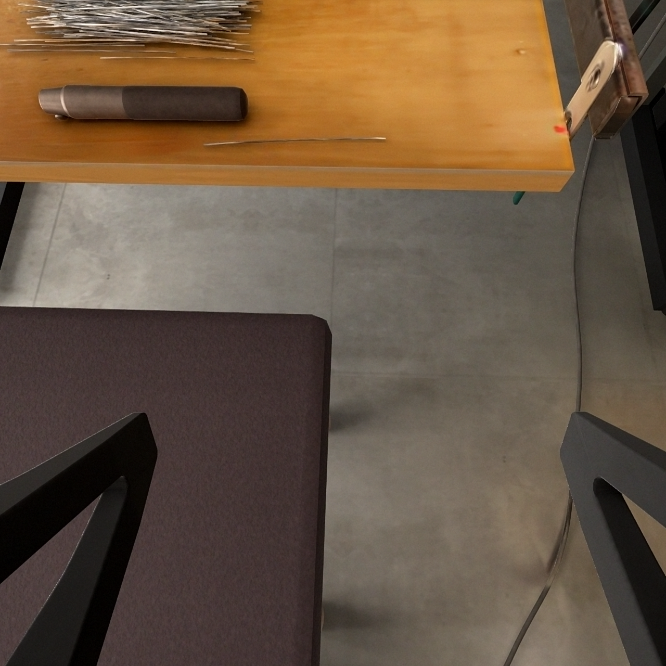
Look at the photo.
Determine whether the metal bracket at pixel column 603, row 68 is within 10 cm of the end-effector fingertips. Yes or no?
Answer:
no
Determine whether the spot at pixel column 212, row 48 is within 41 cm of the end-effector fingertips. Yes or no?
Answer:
yes
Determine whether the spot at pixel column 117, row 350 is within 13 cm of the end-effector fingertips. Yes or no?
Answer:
no
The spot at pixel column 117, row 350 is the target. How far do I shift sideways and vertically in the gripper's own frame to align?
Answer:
18.5 cm left, 12.7 cm down
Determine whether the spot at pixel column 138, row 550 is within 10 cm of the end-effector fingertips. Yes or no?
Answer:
no
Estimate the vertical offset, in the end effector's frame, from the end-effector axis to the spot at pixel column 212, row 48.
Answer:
8.0 cm up
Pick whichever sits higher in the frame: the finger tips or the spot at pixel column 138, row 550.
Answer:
the finger tips
